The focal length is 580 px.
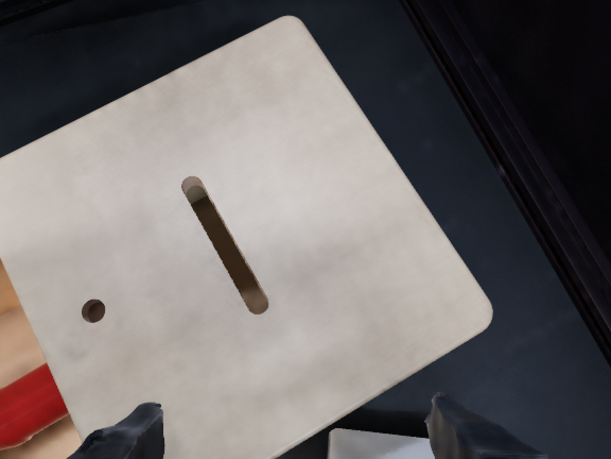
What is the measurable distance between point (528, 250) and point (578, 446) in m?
0.104

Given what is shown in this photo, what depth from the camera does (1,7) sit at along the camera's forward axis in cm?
34.9

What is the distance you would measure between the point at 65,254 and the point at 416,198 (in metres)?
0.132

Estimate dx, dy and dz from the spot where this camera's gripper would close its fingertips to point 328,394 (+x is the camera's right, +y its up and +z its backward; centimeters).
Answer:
(1.0, -1.5, -6.3)

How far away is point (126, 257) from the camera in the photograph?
21.2 centimetres

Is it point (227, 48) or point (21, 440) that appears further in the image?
point (21, 440)

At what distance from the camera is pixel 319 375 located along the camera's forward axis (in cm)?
20.3

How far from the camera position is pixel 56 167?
22.1cm

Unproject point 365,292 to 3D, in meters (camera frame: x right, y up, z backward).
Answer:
(0.022, -0.023, -0.211)

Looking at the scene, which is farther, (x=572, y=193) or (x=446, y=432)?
(x=572, y=193)

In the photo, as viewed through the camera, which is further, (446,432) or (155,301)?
(155,301)

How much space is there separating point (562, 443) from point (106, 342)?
0.236 meters

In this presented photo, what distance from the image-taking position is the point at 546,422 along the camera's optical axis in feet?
1.005

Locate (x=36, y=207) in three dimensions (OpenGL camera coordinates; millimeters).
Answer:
(-101, 8, -217)

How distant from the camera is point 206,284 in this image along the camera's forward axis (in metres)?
0.211

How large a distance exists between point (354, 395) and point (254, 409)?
0.035 meters

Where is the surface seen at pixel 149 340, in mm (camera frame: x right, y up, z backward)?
(-55, -39, -205)

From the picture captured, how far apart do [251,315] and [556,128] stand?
8.41 inches

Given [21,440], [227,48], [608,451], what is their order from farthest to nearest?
[608,451] → [21,440] → [227,48]

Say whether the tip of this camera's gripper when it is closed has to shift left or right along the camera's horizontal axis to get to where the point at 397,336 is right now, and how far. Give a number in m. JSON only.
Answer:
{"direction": "right", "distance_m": 0.035}

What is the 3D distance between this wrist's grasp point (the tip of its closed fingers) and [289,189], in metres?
0.101

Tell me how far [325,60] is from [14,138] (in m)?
0.210

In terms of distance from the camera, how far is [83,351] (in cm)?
20.3

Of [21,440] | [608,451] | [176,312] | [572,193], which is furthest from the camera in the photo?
[572,193]

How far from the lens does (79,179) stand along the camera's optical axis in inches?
8.67

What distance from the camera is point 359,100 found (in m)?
0.354

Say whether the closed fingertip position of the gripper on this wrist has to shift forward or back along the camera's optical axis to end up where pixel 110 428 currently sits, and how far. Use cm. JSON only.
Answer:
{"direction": "back", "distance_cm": 2.0}
